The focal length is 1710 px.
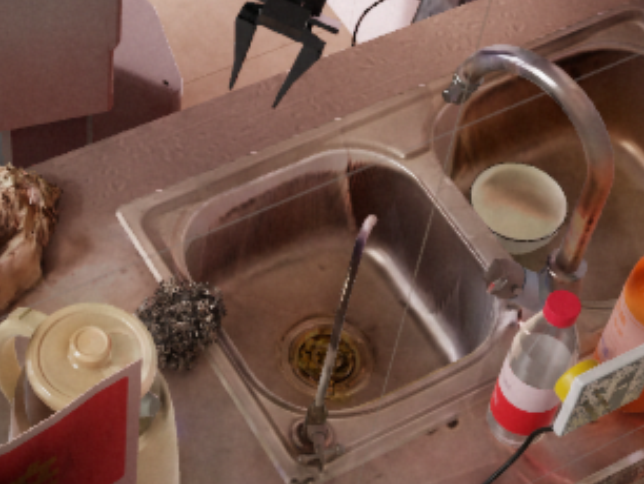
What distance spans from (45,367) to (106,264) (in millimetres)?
360

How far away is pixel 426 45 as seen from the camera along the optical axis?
1.998 metres

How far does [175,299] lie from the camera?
171.6 cm

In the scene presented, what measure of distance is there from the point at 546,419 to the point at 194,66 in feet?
4.878

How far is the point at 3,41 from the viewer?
6.626ft

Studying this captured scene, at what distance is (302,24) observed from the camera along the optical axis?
5.191ft

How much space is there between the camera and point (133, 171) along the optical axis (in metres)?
1.844

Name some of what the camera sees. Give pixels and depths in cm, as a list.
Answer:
- wall socket [630,373]: 143.4 cm

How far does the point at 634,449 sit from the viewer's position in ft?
5.617

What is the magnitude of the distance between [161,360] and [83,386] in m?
0.275

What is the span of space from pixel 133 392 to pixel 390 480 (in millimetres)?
671

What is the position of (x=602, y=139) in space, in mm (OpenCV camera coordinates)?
(252, -92, 1556)

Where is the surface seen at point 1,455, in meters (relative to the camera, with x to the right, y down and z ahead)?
(-0.183, 0.122, 0.966)

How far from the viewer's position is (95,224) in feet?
5.898

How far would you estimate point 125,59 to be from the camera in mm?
2449
